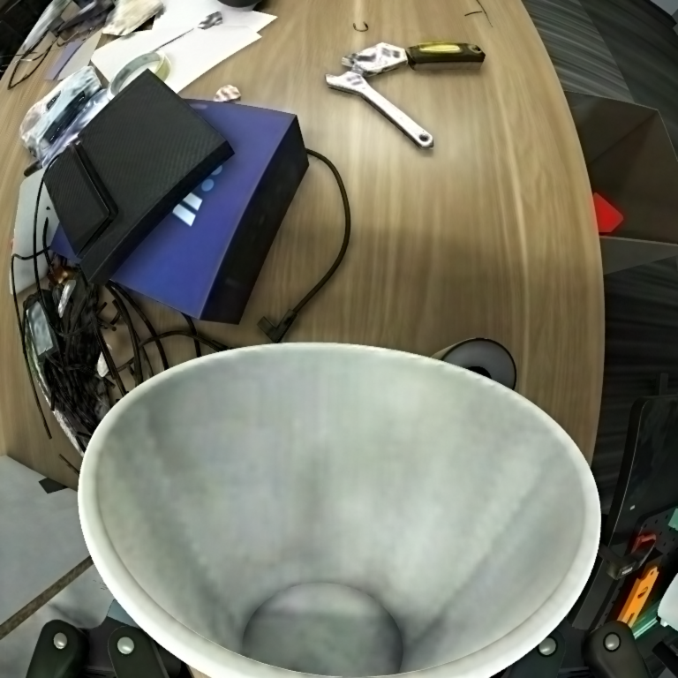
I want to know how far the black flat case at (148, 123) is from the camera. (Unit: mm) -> 197 mm.
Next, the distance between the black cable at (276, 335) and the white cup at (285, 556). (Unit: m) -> 0.201 m.
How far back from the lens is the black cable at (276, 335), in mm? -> 284 mm.
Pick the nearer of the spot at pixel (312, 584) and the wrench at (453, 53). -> The spot at pixel (312, 584).
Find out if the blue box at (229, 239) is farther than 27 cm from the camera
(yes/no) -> No.
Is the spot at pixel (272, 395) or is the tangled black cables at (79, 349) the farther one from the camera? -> The tangled black cables at (79, 349).
